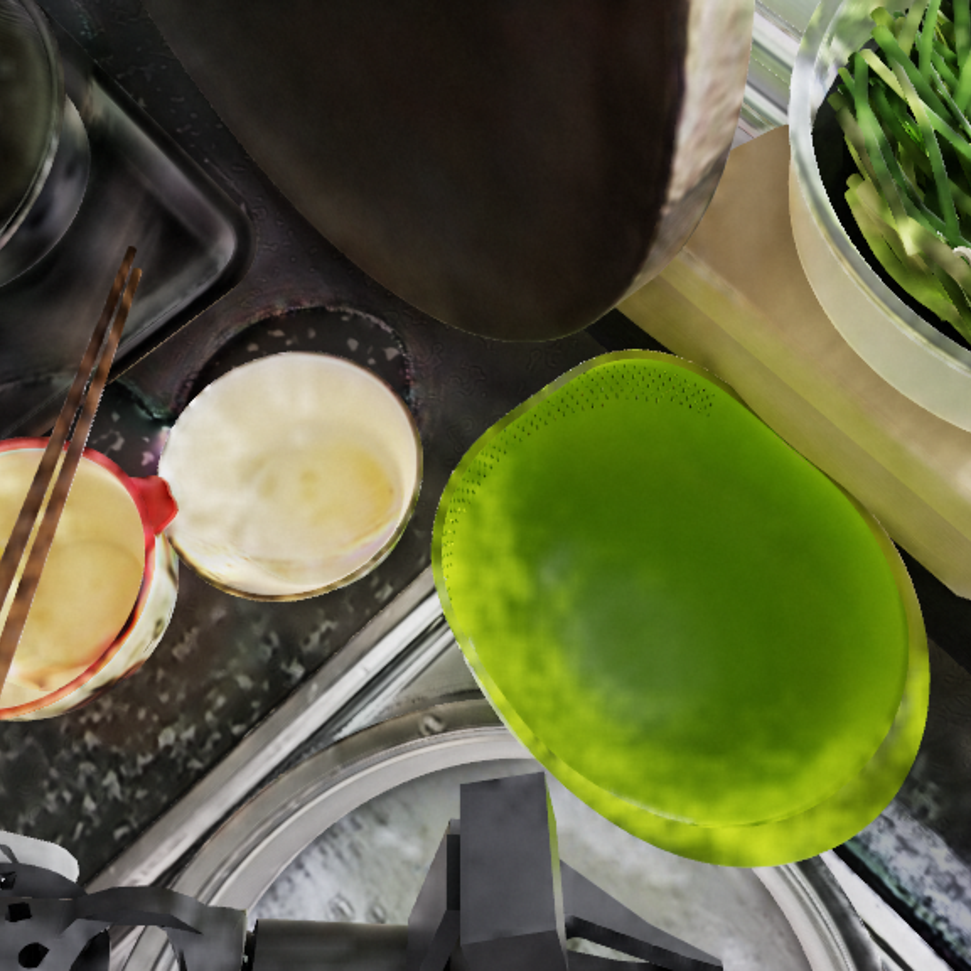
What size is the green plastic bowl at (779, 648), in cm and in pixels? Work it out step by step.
Physical size ≈ 22.6 cm
Opposite edges: (479, 436), (890, 802)
Size in the image = √((890 - 479)² + (802 - 436)²) = 550 px
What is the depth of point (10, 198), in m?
0.501
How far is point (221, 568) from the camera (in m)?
0.458
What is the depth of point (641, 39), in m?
0.290
